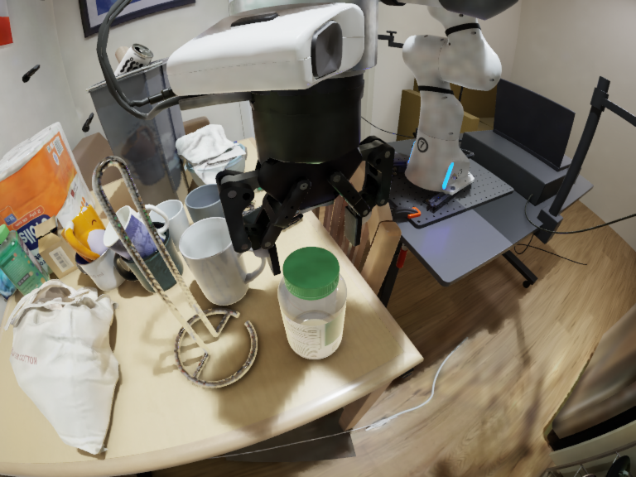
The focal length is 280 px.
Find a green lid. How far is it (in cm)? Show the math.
Location: (306, 262)
Edge pixels: (283, 273), (339, 273)
Size in pixels = 339 - 283 = 56 px
Actual size ~ 5.6 cm
Distance = focal length * actual size / size in pixels = 280 * 5.6 / 56 = 28.0 cm
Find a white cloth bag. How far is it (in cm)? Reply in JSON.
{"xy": [43, 350], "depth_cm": 21.2}
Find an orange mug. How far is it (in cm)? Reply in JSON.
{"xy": [92, 227], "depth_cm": 38.4}
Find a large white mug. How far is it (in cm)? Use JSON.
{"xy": [203, 250], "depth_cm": 42.8}
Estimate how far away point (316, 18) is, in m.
0.082
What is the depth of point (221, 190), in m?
0.170
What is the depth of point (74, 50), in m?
0.811
